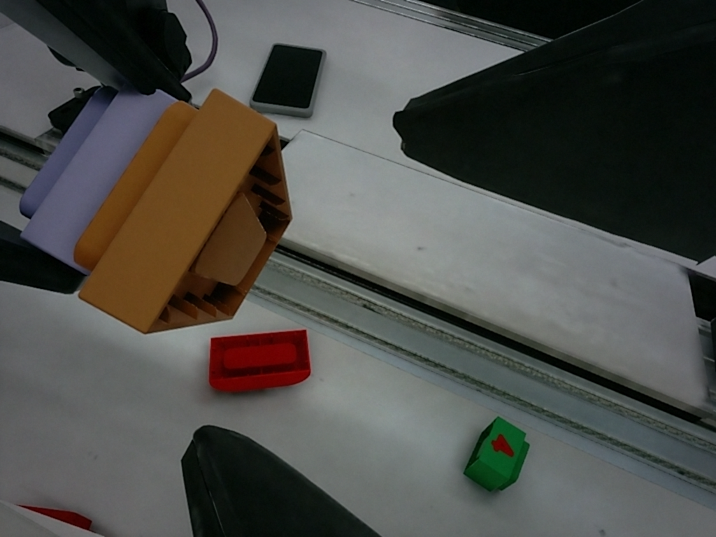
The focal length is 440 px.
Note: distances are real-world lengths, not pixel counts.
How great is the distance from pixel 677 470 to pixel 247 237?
0.379m

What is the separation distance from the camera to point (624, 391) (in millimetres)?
346

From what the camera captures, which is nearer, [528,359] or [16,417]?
[16,417]

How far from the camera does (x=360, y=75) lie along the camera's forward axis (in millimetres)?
569

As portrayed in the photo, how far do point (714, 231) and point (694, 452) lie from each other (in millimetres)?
355

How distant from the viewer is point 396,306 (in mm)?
376

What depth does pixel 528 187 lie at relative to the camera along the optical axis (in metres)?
0.078

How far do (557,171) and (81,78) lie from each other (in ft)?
1.911

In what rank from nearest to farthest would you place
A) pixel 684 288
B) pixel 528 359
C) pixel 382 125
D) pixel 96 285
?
pixel 96 285, pixel 528 359, pixel 684 288, pixel 382 125

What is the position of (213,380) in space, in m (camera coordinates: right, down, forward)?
(-0.090, 0.070, 0.276)

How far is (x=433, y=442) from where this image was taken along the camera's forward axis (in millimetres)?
291

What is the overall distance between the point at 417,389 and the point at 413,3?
703 mm

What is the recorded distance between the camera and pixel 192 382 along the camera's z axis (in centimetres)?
29.8

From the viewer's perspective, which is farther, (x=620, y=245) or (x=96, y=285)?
(x=620, y=245)

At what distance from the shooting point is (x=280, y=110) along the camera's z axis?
489 millimetres

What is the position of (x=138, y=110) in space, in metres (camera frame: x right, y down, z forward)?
(-0.036, -0.026, 0.072)

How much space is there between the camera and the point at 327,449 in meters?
0.281
